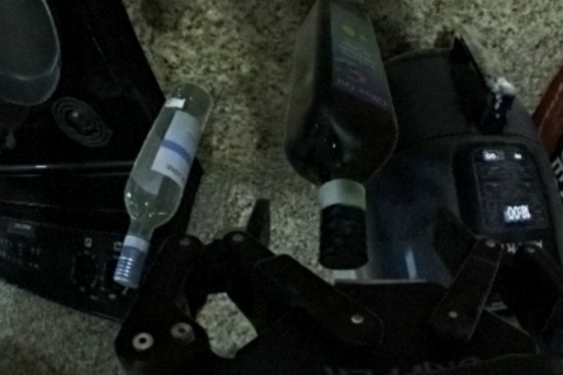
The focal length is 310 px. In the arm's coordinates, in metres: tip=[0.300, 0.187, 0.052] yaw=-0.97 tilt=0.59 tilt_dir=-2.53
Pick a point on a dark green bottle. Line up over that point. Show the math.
Dark green bottle: at (344, 122)
Where the gripper would land: (347, 119)
Gap right in the image ~ -0.003 m
Gap up in the image ~ -0.001 m
Image right, in the arm's axes = (cos(yaw), sin(yaw)) = (cos(-0.97), sin(-0.97)) = (0.565, -0.825)
Image up, in the arm's axes = (-sin(yaw), cos(yaw)) = (0.825, 0.565)
Move = gap right * image right + gap up * image up = -0.003 * (0.565, -0.825) + (-0.001) * (0.825, 0.565) = (-0.003, 0.002) m
Goal = tip + move = (0.300, 0.187) + (-0.003, 0.002) = (0.297, 0.189) m
Distance to move = sqrt((-0.003)**2 + 0.002**2) = 0.004 m
Lined up already (within 0.02 m)? 0.004 < 0.02, so yes
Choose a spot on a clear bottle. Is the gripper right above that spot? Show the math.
Clear bottle: at (151, 189)
Where the gripper would land: (347, 119)
Gap right in the image ~ -0.201 m
Gap up in the image ~ -0.142 m
Image right, in the arm's axes = (cos(yaw), sin(yaw)) = (cos(-0.97), sin(-0.97)) = (0.565, -0.825)
Image up, in the arm's axes = (-sin(yaw), cos(yaw)) = (0.825, 0.565)
Move = gap right * image right + gap up * image up = -0.201 * (0.565, -0.825) + (-0.142) * (0.825, 0.565) = (-0.231, 0.086) m
Goal = tip + move = (0.300, 0.187) + (-0.231, 0.086) = (0.069, 0.273) m
Distance to move = sqrt((-0.231)**2 + 0.086**2) = 0.246 m
Lined up (within 0.02 m)? 0.246 >= 0.02, so no
